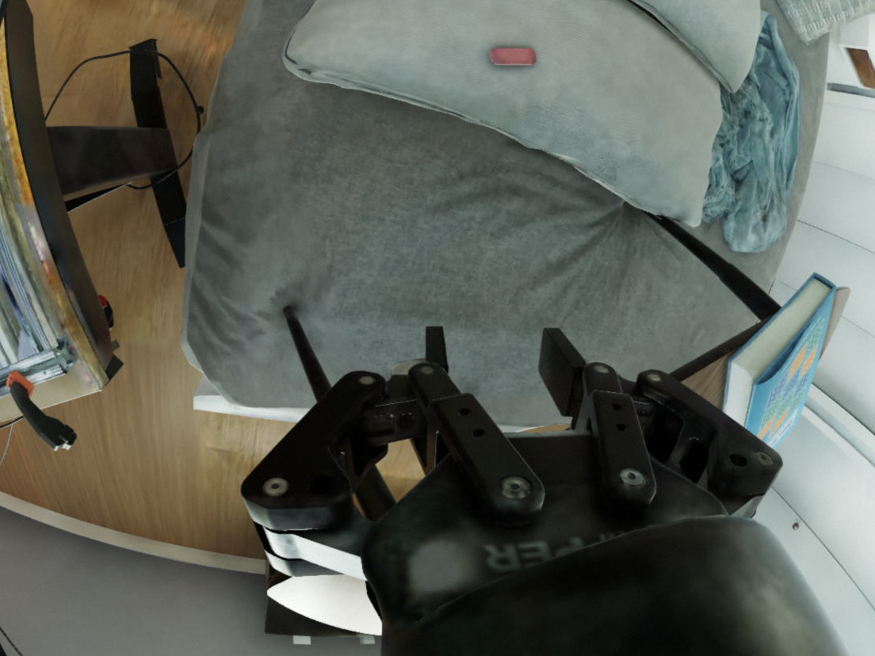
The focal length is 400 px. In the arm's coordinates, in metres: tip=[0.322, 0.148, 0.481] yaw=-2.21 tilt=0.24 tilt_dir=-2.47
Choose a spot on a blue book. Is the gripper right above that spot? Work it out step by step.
Blue book: at (768, 362)
Spot straight below the gripper: (364, 197)
Gap right in the picture ≈ 0.262 m
Gap up in the picture ≈ -0.046 m
Picture right, in the arm's axes = (cos(yaw), sin(yaw)) = (cos(-2.21), sin(-2.21)) = (-0.597, -0.803)
Picture up, in the arm's axes = (-sin(yaw), cos(yaw)) = (0.803, -0.597)
Move = gap right × picture right + gap up × picture up = 0.262 × (-0.597, -0.803) + (-0.046) × (0.803, -0.597) = (-0.193, -0.183) m
Target = tip + move = (0.322, 0.148) + (-0.193, -0.183) = (0.129, -0.035) m
Length of the move = √((-0.193)² + (-0.183)²) = 0.266 m
Lined up (within 0.02 m)? 0.266 ≥ 0.02, so no
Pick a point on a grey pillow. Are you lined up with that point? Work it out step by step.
Grey pillow: at (590, 85)
Spot straight below the gripper: (364, 197)
Gap right in the picture ≈ 0.268 m
Gap up in the picture ≈ 0.178 m
Picture right, in the arm's axes = (cos(yaw), sin(yaw)) = (cos(-2.21), sin(-2.21)) = (-0.597, -0.803)
Picture up, in the arm's axes = (-sin(yaw), cos(yaw)) = (0.803, -0.597)
Move = gap right × picture right + gap up × picture up = 0.268 × (-0.597, -0.803) + 0.178 × (0.803, -0.597) = (-0.017, -0.321) m
Target = tip + move = (0.322, 0.148) + (-0.017, -0.321) = (0.305, -0.173) m
Length of the move = √((-0.017)² + (-0.321)²) = 0.321 m
Lined up (within 0.02 m)? 0.321 ≥ 0.02, so no
